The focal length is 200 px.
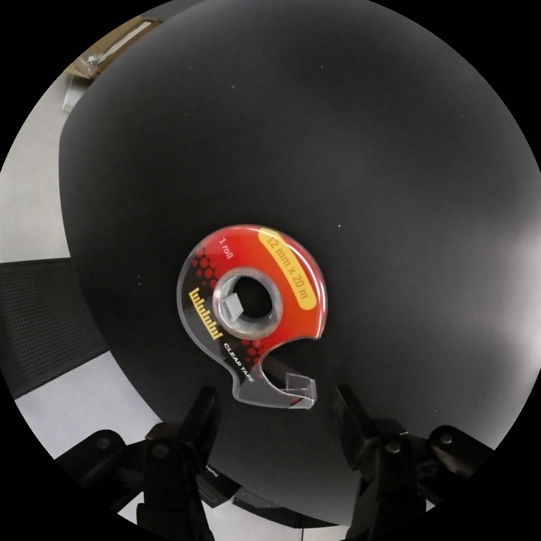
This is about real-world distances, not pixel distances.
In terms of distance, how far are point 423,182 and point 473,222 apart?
0.149 ft

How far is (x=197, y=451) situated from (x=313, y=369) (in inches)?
2.75

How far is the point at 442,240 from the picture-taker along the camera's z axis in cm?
7.8

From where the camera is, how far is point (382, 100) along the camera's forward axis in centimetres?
7.4

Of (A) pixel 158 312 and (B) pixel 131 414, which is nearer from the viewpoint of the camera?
(A) pixel 158 312

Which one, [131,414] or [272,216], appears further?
[131,414]

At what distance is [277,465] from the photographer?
107 millimetres

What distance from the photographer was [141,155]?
0.327 feet

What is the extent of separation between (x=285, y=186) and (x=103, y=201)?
0.138 metres

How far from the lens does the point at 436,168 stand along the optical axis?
0.074 meters

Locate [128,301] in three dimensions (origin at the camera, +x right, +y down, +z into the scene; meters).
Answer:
(-0.096, 0.021, 0.110)

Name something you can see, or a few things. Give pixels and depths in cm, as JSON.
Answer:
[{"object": "tape dispenser", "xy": [288, 283], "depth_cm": 7.7}]

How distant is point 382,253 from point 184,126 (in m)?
0.137

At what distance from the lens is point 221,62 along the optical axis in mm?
85

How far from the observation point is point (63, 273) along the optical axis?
1.160 ft

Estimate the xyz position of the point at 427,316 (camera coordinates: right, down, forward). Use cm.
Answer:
(8.6, 2.5, 8.3)

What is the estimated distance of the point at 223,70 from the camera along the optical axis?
3.38 inches
